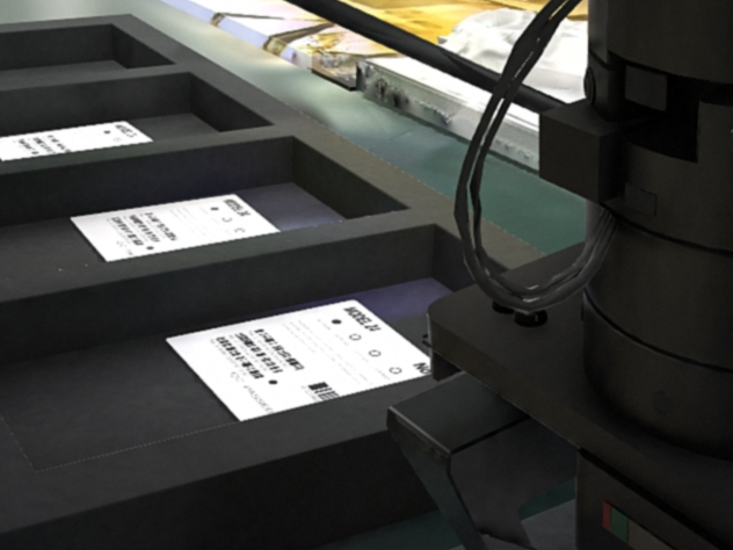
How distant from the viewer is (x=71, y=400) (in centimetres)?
38.4

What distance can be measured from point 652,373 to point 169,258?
26.9 cm

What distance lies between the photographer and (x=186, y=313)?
1.411ft

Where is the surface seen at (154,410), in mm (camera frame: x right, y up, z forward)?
(-64, -41, 381)

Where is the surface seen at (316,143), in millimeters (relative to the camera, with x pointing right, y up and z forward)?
(-22, 57, 551)

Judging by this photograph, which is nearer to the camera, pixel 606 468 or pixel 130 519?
pixel 606 468

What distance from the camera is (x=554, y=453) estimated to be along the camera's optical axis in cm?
24.9

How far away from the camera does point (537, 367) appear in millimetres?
208

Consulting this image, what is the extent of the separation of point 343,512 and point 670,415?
16.5 cm

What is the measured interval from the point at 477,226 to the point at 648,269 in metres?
0.032

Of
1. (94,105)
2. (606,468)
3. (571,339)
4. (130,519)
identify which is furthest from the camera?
(94,105)

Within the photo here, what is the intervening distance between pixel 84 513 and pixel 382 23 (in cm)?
13.5

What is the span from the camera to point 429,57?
1.014 feet

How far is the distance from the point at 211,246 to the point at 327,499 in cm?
13.6

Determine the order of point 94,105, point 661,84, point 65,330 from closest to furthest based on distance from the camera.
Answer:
1. point 661,84
2. point 65,330
3. point 94,105

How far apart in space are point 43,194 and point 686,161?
0.385 metres

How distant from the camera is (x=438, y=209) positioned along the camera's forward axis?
0.483m

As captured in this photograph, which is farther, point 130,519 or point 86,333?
point 86,333

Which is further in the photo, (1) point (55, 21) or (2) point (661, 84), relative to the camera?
(1) point (55, 21)

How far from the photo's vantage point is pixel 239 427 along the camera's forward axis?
0.330m

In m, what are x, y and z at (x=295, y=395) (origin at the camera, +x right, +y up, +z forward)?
(-0.022, -0.037, 0.388)

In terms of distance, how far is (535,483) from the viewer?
0.249 meters

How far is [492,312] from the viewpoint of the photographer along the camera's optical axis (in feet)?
0.738
